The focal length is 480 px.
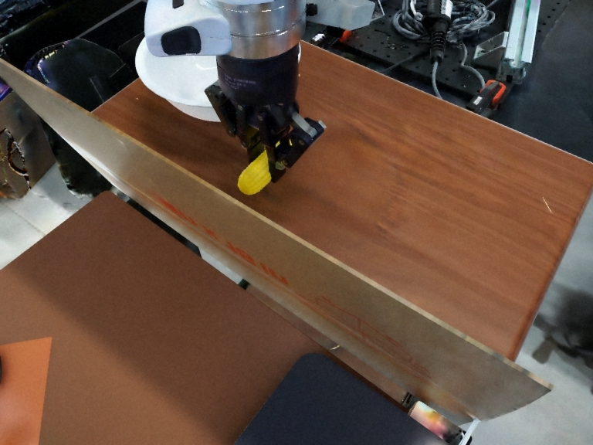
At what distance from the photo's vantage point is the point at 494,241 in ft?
1.752

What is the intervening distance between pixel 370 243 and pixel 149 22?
1.010 feet

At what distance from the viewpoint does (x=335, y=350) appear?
46.80 inches

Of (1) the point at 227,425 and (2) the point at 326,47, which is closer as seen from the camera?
(1) the point at 227,425

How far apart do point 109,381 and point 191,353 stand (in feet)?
0.317

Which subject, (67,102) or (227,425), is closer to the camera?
(67,102)

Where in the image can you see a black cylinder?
[435,14]

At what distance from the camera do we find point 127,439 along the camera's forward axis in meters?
0.520

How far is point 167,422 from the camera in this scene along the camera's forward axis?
1.739 ft

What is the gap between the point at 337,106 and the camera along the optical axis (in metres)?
0.661

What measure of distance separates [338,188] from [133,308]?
29.6 cm

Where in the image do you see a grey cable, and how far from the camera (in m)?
[459, 28], 0.780 m

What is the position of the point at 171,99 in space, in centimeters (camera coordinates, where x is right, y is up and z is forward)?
(-14.5, 14.4, 56.5)

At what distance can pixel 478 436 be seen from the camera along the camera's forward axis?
1.135 metres

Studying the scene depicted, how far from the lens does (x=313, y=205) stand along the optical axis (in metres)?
0.565

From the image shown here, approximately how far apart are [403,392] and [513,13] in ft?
2.685

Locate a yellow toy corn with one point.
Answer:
(253, 180)

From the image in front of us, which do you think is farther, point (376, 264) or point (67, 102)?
point (376, 264)

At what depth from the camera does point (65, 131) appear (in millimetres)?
564

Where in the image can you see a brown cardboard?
[159,178]

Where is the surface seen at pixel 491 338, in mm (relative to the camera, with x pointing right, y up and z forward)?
(189, -113, 470)
